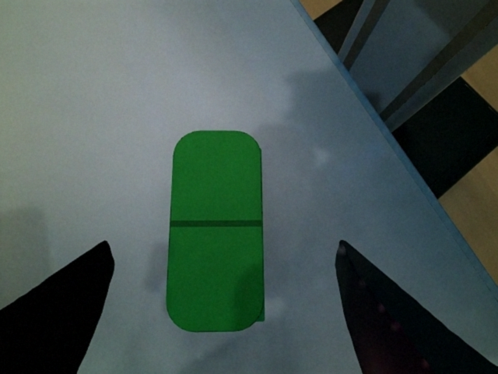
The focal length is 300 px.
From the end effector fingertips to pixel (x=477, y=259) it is five inches.
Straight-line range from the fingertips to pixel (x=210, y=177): one inch.
